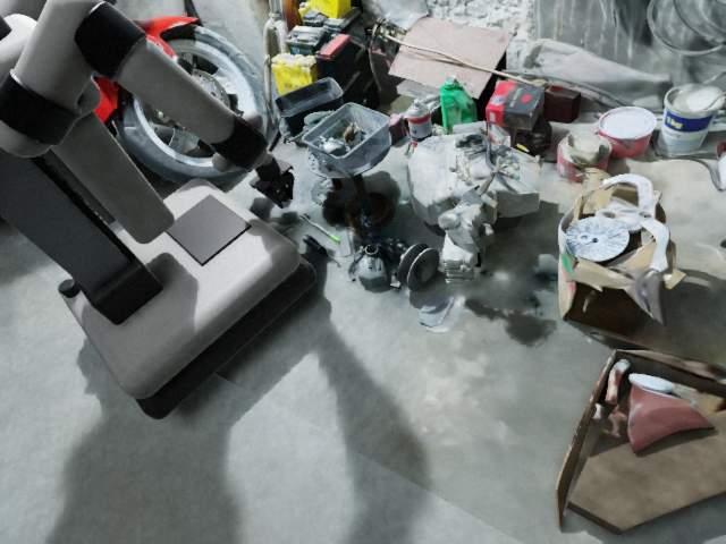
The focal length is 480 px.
Depth to the spray can at (x=418, y=122), please.
=> About 1.289 m from the camera.
Please compare the brown board at (x=480, y=41) and the surface at (x=211, y=141) and say which is nearer to the camera.
=> The surface at (x=211, y=141) is the nearer one.
Give me the depth of the cardboard box at (x=631, y=274).
=> Close to 0.843 m.
Along the viewing direction, how far away is the red paint can at (x=632, y=122)?
=> The red paint can at (x=632, y=122) sits about 1.254 m away.
Does the surface at (x=247, y=415) or the white curved strip at (x=647, y=193) sit farther from the camera?
=> That would be the surface at (x=247, y=415).
